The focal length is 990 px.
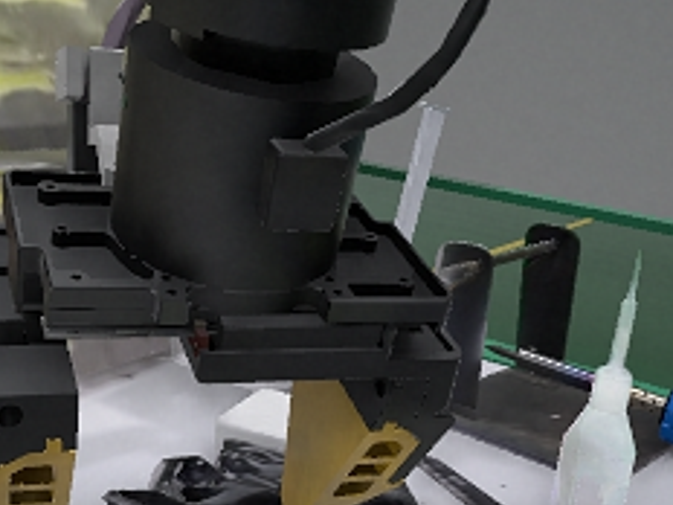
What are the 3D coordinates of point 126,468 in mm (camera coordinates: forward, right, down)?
(388, -84, 86)

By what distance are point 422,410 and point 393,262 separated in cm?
4.0

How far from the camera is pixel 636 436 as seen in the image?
18.68 inches

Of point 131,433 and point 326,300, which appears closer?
point 326,300

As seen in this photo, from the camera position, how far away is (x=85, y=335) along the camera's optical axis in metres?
0.22

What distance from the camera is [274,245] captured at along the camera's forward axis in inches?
8.76

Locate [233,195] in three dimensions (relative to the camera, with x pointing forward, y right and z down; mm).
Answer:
(215, -22, -12)

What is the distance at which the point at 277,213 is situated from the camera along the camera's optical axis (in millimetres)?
210

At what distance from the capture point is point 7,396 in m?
0.22

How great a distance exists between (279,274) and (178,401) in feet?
0.83

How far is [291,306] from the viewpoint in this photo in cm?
23.4

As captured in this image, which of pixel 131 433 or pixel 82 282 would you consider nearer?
pixel 82 282

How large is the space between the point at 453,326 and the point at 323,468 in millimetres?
214

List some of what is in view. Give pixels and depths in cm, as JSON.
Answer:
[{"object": "white squeeze bottle", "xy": [593, 433], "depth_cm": 37.7}]

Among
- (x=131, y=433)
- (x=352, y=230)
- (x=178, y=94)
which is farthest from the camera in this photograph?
(x=131, y=433)

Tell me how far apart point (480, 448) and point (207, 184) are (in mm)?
273

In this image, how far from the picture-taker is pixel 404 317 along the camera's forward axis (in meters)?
0.24

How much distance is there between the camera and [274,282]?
0.23 metres
